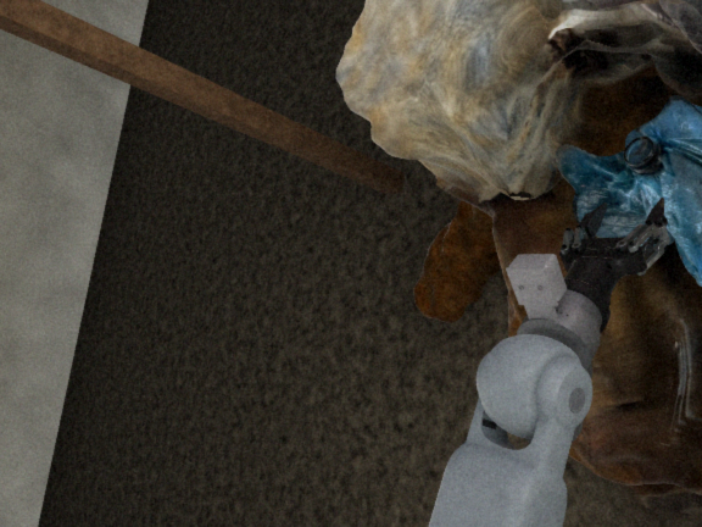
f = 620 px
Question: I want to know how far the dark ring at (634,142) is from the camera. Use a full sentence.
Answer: In this image, the depth of the dark ring at (634,142) is roughly 0.80 m.

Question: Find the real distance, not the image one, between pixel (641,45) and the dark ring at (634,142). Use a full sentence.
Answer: Pixel (641,45) and the dark ring at (634,142) sit about 0.14 m from each other.

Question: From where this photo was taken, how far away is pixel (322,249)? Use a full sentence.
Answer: Pixel (322,249) is at a depth of 2.34 m.

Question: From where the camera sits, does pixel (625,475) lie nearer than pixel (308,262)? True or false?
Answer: true

